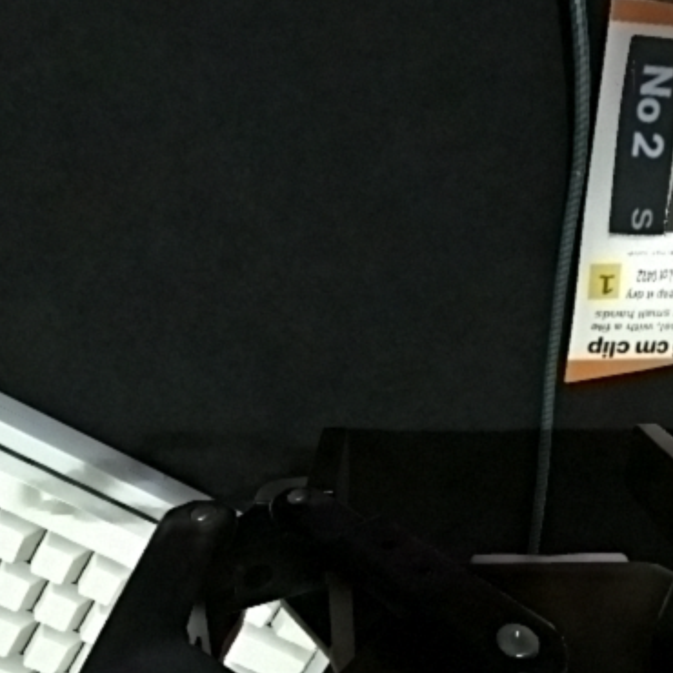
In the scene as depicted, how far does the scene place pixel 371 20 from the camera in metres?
0.184

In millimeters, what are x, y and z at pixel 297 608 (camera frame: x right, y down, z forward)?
(-7, 59, 108)

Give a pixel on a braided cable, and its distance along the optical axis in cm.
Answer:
(566,250), 18.3 cm

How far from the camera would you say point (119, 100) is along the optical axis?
0.199m

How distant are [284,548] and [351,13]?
6.73 inches

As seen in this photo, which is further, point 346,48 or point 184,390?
point 184,390

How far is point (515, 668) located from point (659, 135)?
18.1 centimetres

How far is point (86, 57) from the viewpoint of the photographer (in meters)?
0.197

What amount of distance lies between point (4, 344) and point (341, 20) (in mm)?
177

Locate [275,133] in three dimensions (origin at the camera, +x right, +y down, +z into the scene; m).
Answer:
(-0.019, -0.071, 0.195)

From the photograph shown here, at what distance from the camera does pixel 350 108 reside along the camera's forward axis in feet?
0.625

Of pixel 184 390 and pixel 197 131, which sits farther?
pixel 184 390

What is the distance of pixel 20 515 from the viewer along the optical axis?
208 mm

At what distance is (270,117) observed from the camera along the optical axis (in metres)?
0.194

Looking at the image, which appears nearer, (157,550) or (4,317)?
(157,550)

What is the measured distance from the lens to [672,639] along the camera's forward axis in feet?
0.199

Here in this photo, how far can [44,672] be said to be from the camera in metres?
0.214

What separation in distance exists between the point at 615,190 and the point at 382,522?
15.1 centimetres
